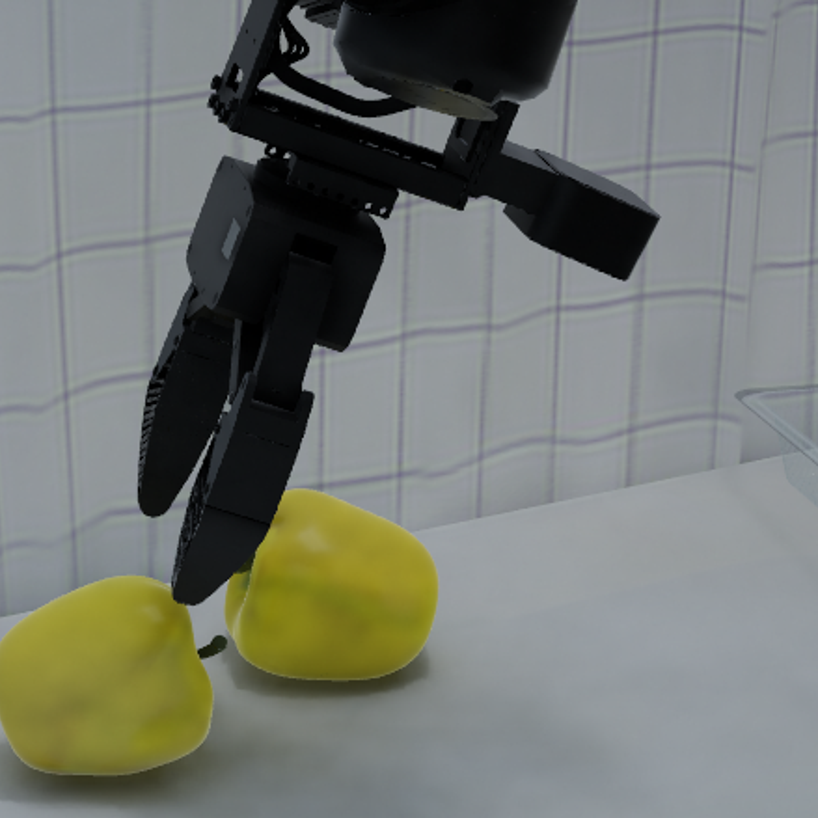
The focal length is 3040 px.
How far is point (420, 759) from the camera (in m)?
1.238
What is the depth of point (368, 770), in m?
1.229
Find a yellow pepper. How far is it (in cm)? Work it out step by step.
Position in the image: (79, 694)
Endpoints: (82, 587), (143, 771)
Apparent size = √((143 - 82)² + (771 - 587)²) = 194 px
Actual size ≈ 7.7 cm
Distance from the camera = focal length · actual size / apparent size = 3040 · 7.7 / 194 = 120.7 cm
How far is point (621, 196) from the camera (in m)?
1.161
